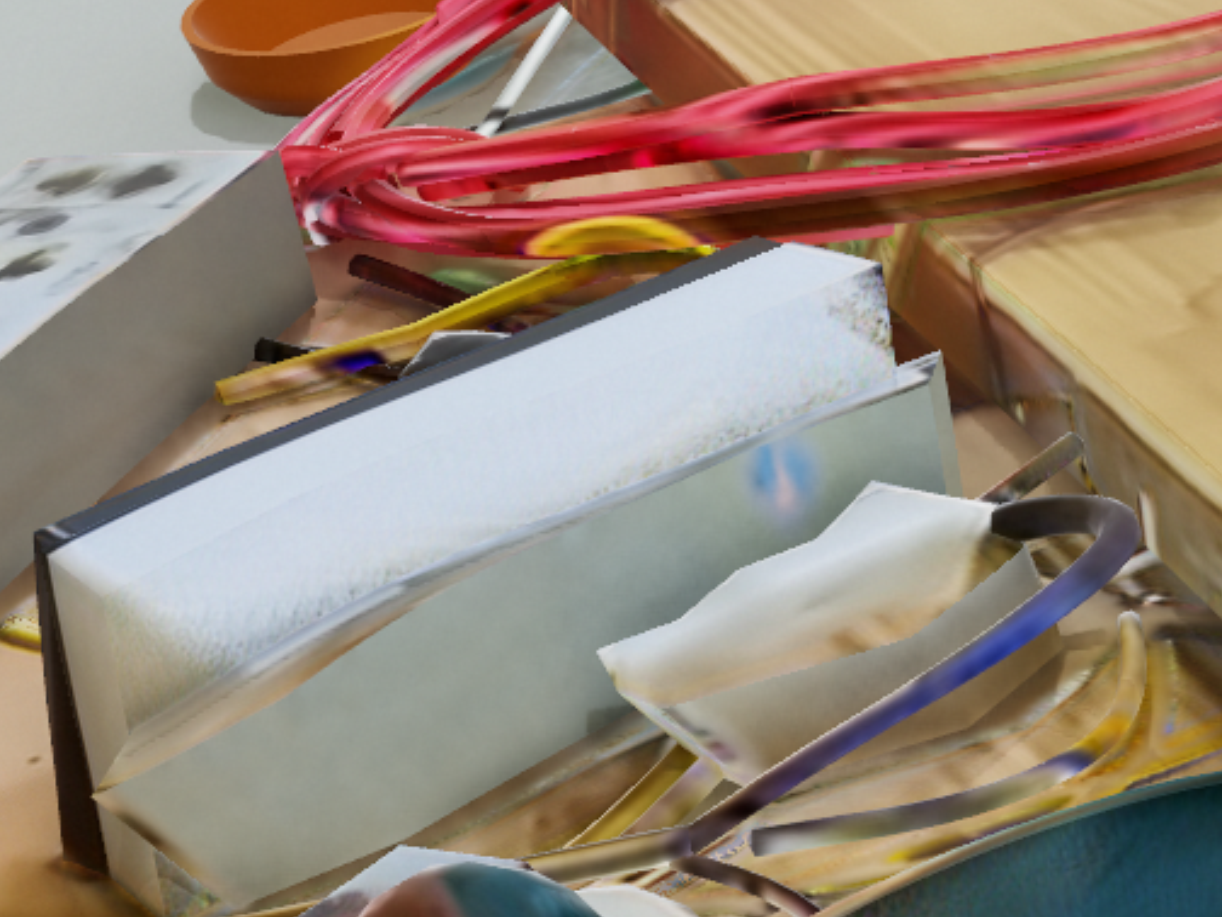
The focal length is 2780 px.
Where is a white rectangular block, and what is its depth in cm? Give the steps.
Position in the image: (454, 539)
Edges: (51, 751), (947, 386)
Span in pixels = sqrt((947 - 51)**2 + (751 - 386)**2) = 967 px
Physical span ~ 12.0 cm
Distance from the camera = focal length * physical span / span in pixels = 2780 * 12.0 / 967 = 34.5 cm
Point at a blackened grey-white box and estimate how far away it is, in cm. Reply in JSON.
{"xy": [49, 323], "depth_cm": 40.9}
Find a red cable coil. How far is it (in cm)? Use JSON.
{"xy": [1058, 61], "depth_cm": 40.7}
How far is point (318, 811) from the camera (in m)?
0.328
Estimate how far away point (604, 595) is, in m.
0.338
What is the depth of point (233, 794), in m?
0.322
